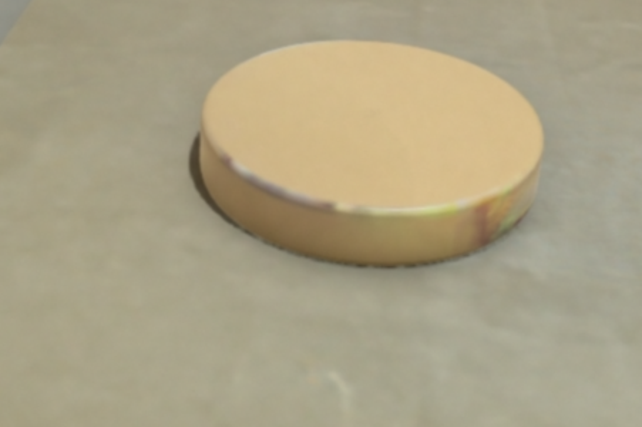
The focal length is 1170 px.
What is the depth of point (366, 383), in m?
0.251
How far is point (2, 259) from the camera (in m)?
0.274
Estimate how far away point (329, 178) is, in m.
0.289
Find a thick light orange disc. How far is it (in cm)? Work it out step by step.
Location: (449, 131)
Opposite edges: (200, 141), (540, 165)
Apparent span = sqrt((540 - 200)**2 + (165 - 141)**2) = 341 px
Real span ~ 8.8 cm
Distance from the camera = focal length * real span / apparent span = 1170 * 8.8 / 341 = 30.2 cm
